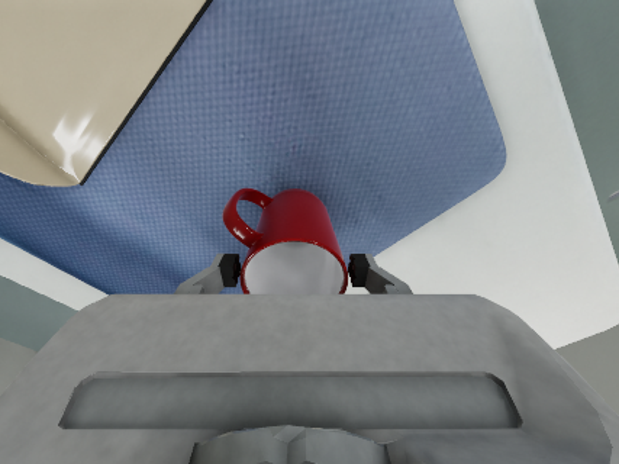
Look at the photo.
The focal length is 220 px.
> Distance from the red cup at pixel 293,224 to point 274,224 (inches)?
0.5 in
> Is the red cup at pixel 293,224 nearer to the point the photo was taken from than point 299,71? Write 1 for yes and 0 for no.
1
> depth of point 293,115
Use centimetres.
17.6 cm
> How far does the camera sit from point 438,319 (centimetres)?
10.0 cm
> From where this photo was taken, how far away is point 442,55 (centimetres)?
16.4 cm
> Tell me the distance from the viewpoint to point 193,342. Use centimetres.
8.4 cm
